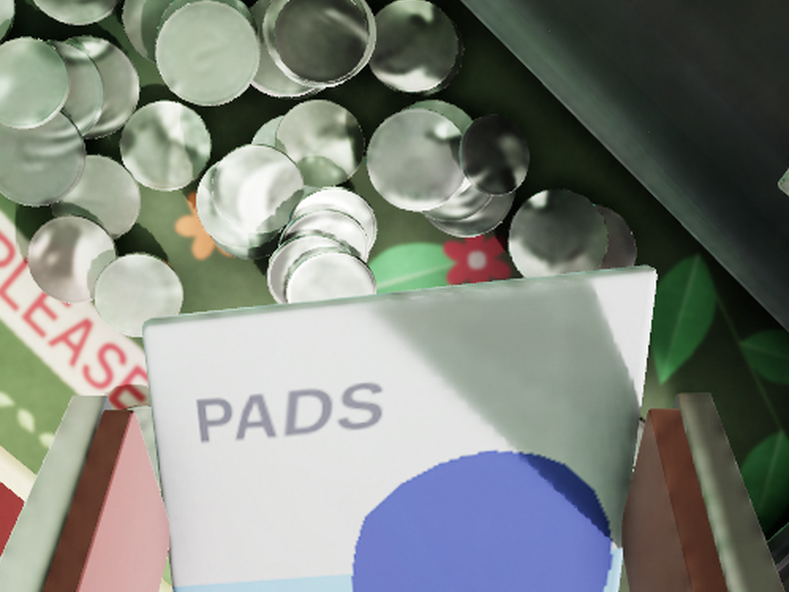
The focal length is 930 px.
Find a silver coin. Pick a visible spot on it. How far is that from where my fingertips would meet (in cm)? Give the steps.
Where the fingertips would meet: at (393, 473), depth ≈ 10.2 cm
Silver coin: at (421, 176), depth ≈ 22.5 cm
Forward = object depth − fingertip depth = 22.5 − 10.2 = 12.3 cm
Right of the fingertips ≈ 0.3 cm
Down from the fingertips ≈ -3.8 cm
Distance = √(forward² + right² + down²) = √(12.3² + 0.3² + (-3.8)²) = 12.9 cm
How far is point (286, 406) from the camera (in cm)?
10.7
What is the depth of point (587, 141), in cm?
23.5
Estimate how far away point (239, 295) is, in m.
0.231
